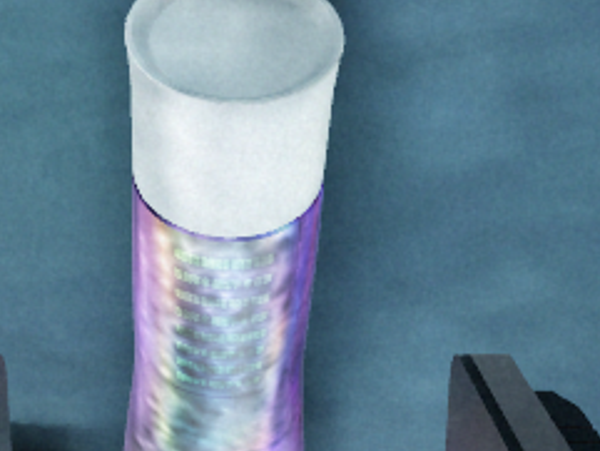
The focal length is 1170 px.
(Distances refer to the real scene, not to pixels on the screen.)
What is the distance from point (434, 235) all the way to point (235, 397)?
0.175 ft

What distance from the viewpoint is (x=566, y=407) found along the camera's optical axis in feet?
0.47

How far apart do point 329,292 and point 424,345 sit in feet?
0.10

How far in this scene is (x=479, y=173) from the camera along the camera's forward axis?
0.23 metres

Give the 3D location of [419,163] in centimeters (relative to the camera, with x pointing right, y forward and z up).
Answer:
(2.3, 23.1, 1.2)

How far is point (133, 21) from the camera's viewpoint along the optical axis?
0.18 meters

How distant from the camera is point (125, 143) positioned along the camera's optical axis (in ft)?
0.73

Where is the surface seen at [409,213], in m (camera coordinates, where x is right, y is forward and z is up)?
(0.022, 0.240, 0.002)

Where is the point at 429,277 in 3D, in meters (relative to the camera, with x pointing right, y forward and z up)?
(0.028, 0.254, -0.011)

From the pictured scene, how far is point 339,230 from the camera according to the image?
9.57 inches

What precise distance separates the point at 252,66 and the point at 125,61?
1.48 inches

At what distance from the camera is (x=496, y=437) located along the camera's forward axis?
0.13 metres

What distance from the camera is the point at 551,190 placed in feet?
0.78

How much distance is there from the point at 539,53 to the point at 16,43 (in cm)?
9.3

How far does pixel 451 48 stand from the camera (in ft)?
0.69

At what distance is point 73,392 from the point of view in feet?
0.92
